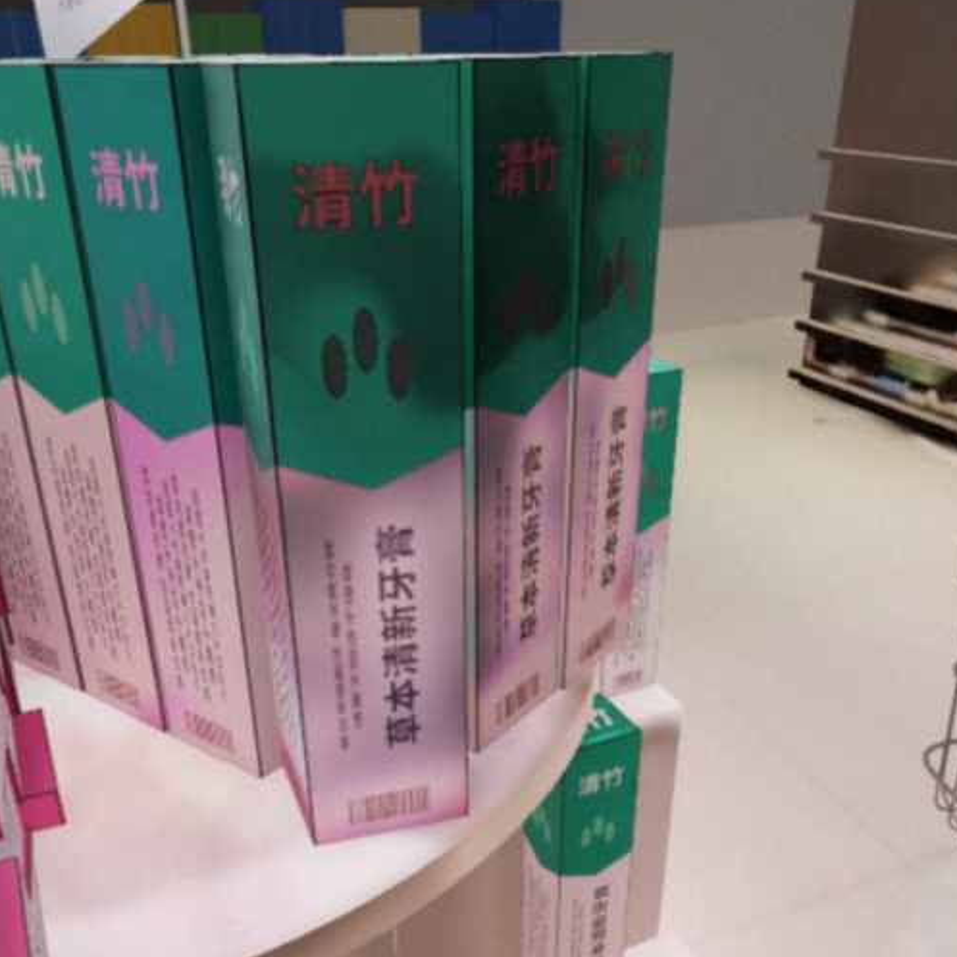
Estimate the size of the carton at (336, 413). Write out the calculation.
Actual size ~ 21.8 cm
Edges: (330, 59), (344, 841)
Size in the image = sqrt((344 - 330)**2 + (841 - 59)**2) = 782 px
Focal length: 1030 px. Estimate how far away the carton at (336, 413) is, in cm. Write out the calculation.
Distance from the camera = focal length * actual size / size in the image = 1030 * 21.8 / 782 = 28.7 cm
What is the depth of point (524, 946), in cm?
70.9
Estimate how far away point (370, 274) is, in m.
0.249
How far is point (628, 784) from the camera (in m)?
0.621
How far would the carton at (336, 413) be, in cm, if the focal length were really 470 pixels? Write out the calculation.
Distance from the camera = focal length * actual size / size in the image = 470 * 21.8 / 782 = 13.1 cm
